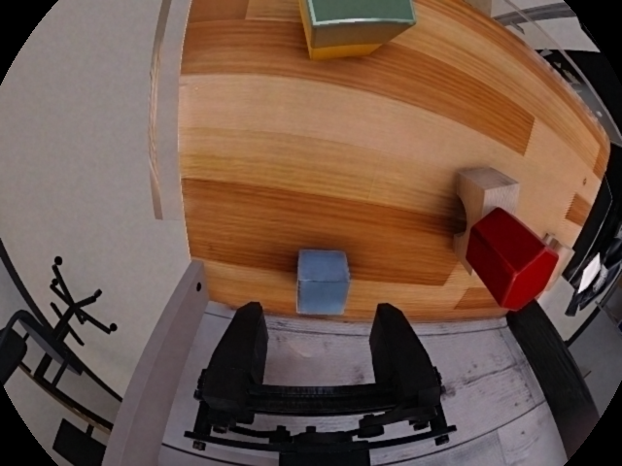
Q1. Any idea how far the red block at (523, 265) is from the blue block at (334, 280)? Give it in inches. Answer in a sentence.
A1. They're about 3.8 inches apart.

Q2. Which is nearer to us in this shot, the spot at pixel (329, 186) or the red block at (523, 265)? Answer in a sentence.
A2. The red block at (523, 265) sits closer.

Q3. What's the camera's distance to the spot at pixel (431, 383)? Give it in inches. Tell me briefly.
A3. 2.6 inches or so.

Q4. camera distance: the blue block at (334, 280) less than the spot at pixel (333, 461)?
A4. No

Q5. Depth reading at the spot at pixel (340, 188)? Give it in inches. Tell me briefly.
A5. About 5.1 inches.

Q6. How far does the camera sit from the spot at pixel (308, 124)? Give it in inches. Answer in a sentence.
A6. It's about 4.4 inches away.

Q7. Can you measure the spot at pixel (431, 383) to the spot at pixel (333, 461)? Give it in inches. Tell me briefly.
A7. Somewhere around 1.7 inches.

